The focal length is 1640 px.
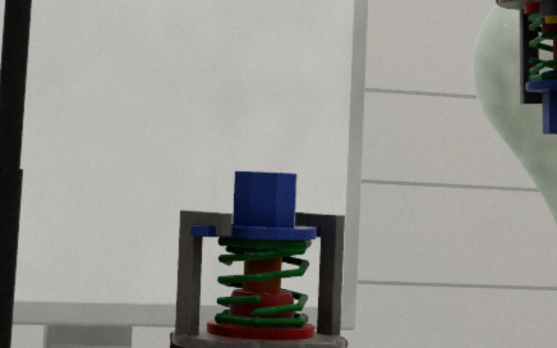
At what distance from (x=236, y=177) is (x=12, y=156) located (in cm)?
57.8

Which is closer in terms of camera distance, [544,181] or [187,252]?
[187,252]

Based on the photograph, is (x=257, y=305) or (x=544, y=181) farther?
(x=544, y=181)

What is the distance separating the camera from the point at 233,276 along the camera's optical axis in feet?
1.956

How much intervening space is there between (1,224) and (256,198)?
58.5 cm

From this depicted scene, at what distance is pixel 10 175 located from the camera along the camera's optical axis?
3.773ft

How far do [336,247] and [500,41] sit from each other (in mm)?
514

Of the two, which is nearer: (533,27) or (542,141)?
(533,27)

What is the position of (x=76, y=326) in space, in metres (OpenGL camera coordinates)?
(-0.187, -0.141, -1.512)

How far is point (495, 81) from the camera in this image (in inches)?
43.35

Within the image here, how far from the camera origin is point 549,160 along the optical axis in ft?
3.613

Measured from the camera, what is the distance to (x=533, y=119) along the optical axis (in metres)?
1.094

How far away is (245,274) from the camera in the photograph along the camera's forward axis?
0.594m

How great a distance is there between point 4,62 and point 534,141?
0.373 m

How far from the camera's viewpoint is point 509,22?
1.099m

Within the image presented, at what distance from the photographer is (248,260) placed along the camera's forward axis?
59.3cm

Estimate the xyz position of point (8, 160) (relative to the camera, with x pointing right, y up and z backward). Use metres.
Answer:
(-0.191, 0.009, -1.151)

